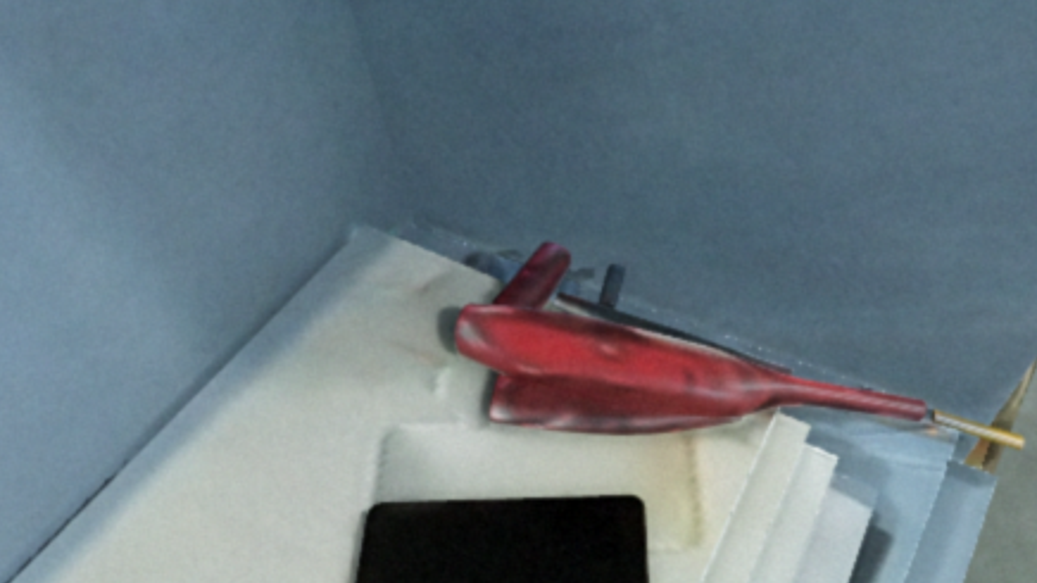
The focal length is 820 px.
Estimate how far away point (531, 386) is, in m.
0.464
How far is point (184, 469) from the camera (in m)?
0.450
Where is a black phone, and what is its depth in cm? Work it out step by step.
Location: (434, 548)
Edges: (356, 569), (649, 560)
Span in pixels = sqrt((649 - 356)^2 + (569 - 560)^2) = 293 px
Actual span ≈ 14.7 cm
Distance = focal length * actual span / span in pixels = 820 * 14.7 / 293 = 41.1 cm
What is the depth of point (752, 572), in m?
0.452
